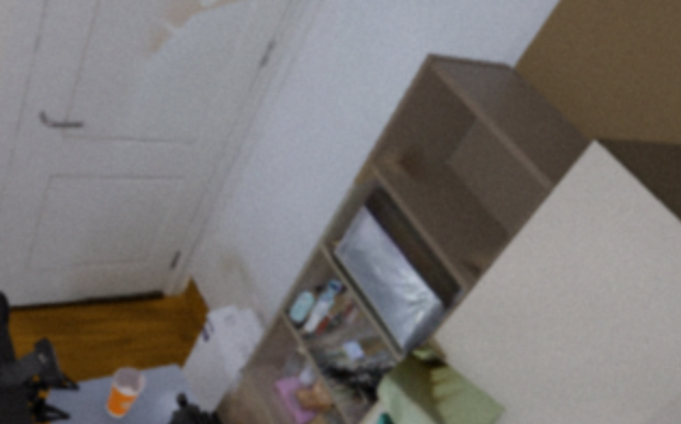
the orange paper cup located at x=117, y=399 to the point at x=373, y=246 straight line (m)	0.81
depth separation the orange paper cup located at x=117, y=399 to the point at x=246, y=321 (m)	0.84
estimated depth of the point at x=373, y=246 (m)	2.02
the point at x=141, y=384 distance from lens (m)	2.02
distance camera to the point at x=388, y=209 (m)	1.97
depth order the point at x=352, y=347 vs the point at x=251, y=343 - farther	point at x=251, y=343
